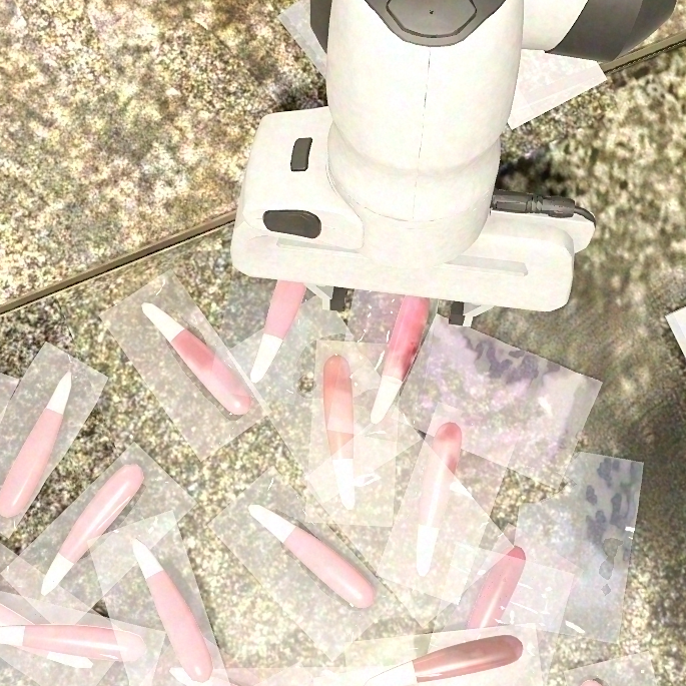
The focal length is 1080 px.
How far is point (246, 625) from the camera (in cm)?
69.4
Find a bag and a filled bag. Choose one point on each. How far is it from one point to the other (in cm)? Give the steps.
Bag: at (393, 517), depth ≈ 67.9 cm
Filled bag: at (183, 343), depth ≈ 70.0 cm
Difference in the image plane ≈ 17.4 cm
Depth difference = 70.0 - 67.9 = 2.1 cm
Distance = √(difference in the image plane² + depth difference²) = √(17.4² + 2.1²) = 17.5 cm
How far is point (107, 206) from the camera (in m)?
0.731
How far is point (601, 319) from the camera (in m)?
0.726
